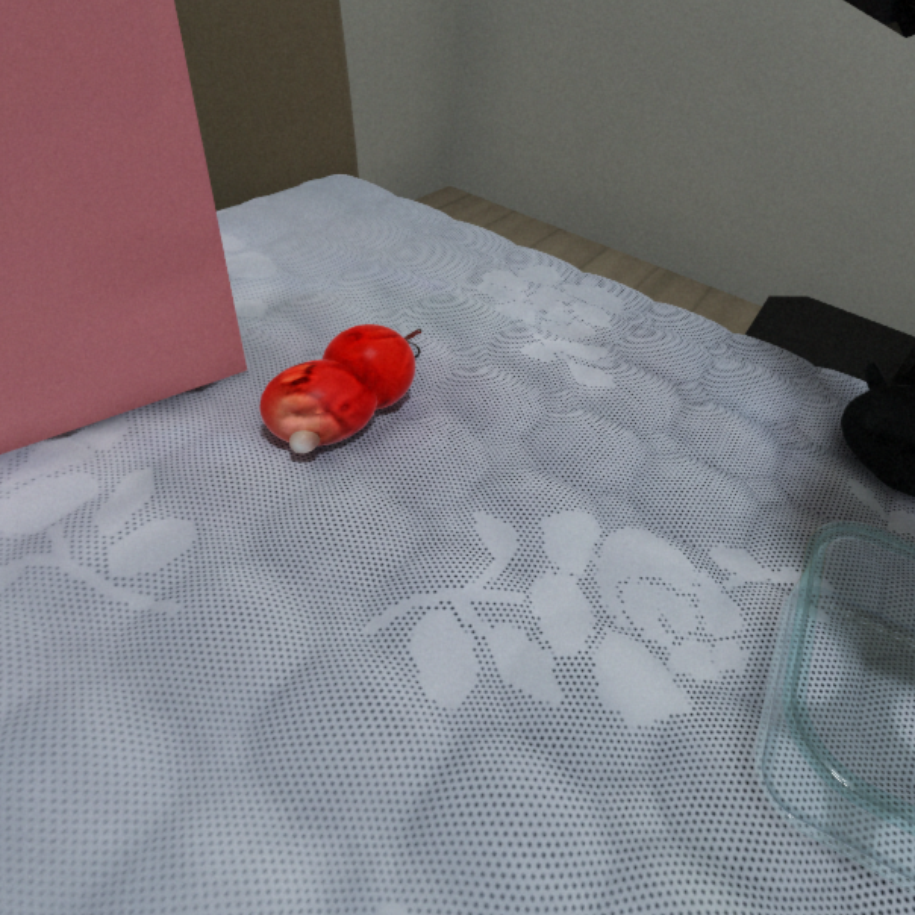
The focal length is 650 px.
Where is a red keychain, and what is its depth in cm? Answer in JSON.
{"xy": [293, 406], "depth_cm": 34.3}
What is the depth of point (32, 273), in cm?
29.2
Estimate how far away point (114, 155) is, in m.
0.293
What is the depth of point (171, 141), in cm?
30.8
